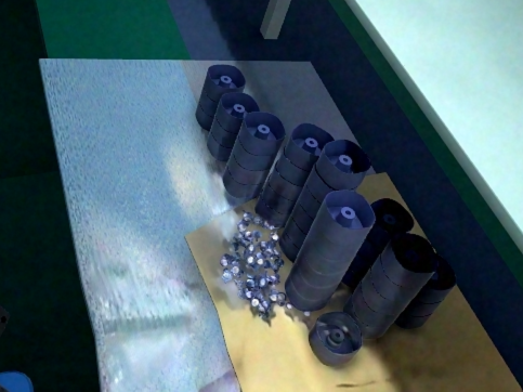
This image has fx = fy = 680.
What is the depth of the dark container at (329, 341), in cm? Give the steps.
Actual size ≈ 9.1 cm
Edges: (322, 314), (347, 363)
Size in the image = √((347 - 322)² + (363 - 314)²) = 55 px
Distance from the camera = focal length · actual size / size in the image = 680 · 9.1 / 55 = 112.5 cm
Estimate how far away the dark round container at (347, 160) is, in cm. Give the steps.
Actual size ≈ 8.8 cm
Edges: (320, 153), (365, 176)
Size in the image = √((365 - 320)² + (176 - 153)²) = 51 px
Distance from the camera = focal length · actual size / size in the image = 680 · 8.8 / 51 = 117.3 cm
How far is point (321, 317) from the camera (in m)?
1.198
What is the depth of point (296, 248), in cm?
129.0
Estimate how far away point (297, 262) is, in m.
1.199
